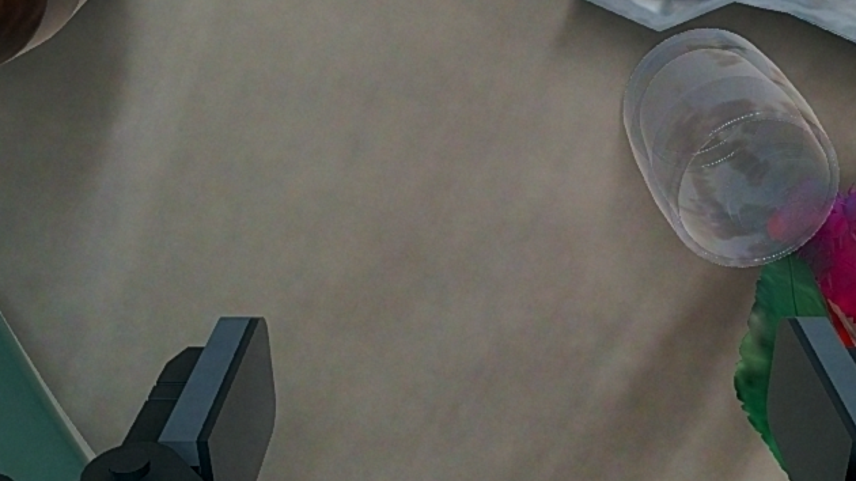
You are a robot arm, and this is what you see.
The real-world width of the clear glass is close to 0.050 m.
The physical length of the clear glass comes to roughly 0.080 m.
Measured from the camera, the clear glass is 0.275 m away.
